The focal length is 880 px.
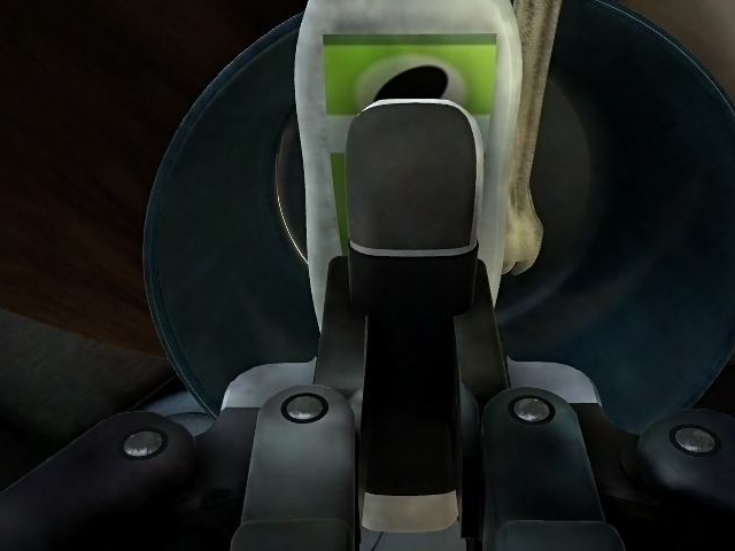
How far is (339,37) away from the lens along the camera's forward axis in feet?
0.482

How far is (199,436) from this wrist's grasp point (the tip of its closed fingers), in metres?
0.051

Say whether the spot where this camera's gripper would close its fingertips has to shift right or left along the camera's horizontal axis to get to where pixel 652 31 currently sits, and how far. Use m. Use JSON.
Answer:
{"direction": "right", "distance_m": 0.062}

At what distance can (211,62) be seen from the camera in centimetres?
28.6

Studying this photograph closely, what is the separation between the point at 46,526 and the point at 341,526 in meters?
0.031

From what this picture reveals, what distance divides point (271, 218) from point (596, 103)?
11.6cm

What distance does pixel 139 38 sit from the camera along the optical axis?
0.282 metres

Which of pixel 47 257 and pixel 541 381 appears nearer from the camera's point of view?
pixel 541 381

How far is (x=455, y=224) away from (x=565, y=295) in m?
0.206

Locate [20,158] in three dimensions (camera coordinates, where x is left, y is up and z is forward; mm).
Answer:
(119, 40, 304)

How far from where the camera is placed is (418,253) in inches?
4.93

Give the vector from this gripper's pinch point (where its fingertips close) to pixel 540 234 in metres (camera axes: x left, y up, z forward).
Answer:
(-0.048, 0.019, 0.127)

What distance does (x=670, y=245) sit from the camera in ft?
0.922

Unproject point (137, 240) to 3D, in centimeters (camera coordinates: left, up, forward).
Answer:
(8.3, 1.3, 32.1)

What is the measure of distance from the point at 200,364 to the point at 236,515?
17.3 cm

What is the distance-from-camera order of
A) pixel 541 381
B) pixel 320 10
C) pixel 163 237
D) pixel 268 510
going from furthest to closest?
1. pixel 163 237
2. pixel 320 10
3. pixel 541 381
4. pixel 268 510

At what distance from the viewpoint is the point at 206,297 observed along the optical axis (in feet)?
0.913

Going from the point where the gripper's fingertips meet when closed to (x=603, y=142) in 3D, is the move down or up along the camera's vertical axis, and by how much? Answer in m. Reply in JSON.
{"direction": "up", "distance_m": 0.050}

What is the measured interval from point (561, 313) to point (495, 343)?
20.2 centimetres

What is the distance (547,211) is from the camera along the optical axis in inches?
12.30

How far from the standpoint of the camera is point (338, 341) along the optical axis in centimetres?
12.4

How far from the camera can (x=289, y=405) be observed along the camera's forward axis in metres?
0.108

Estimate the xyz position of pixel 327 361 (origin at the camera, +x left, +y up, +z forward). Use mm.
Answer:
(5, -12, 120)

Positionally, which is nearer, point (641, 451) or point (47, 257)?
point (641, 451)

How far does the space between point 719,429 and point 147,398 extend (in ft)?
3.966

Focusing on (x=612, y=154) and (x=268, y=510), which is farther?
(x=612, y=154)

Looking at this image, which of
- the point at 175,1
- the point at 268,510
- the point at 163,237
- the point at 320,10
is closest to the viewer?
the point at 268,510
